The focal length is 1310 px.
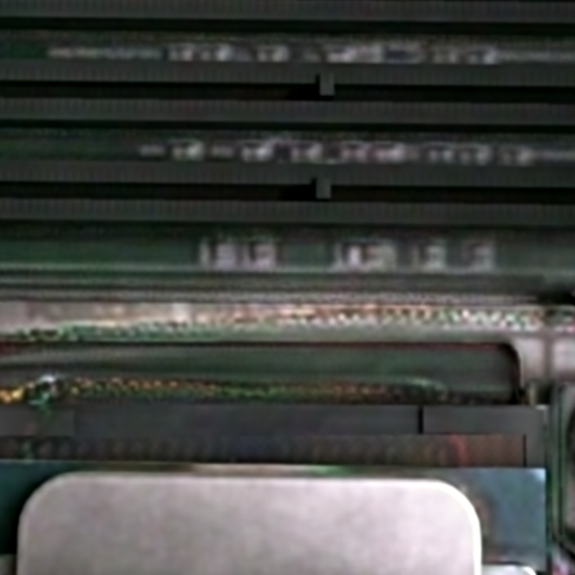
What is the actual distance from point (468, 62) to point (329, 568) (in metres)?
0.06

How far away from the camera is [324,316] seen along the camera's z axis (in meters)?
0.13

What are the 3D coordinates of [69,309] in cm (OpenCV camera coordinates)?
(-2.2, 0.2, 13.1)

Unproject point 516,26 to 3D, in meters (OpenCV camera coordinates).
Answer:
(0.023, -0.026, 0.132)

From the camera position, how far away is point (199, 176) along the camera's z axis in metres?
0.13

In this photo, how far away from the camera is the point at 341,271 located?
134 millimetres

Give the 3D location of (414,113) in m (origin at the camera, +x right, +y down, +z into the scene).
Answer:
(0.012, -0.017, 0.129)

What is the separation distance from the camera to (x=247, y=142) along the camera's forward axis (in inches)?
5.28

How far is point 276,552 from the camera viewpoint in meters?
0.11

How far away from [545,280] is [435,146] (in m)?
0.02

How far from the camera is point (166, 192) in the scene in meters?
0.13

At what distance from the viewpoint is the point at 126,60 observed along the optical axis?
128 millimetres

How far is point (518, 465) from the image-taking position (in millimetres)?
130

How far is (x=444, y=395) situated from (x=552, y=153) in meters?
0.03

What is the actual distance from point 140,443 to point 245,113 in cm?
3.4

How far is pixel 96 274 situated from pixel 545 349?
4.6 cm

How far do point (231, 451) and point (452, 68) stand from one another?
4.3 cm

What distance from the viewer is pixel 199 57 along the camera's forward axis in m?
0.13

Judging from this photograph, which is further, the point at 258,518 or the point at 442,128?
the point at 442,128
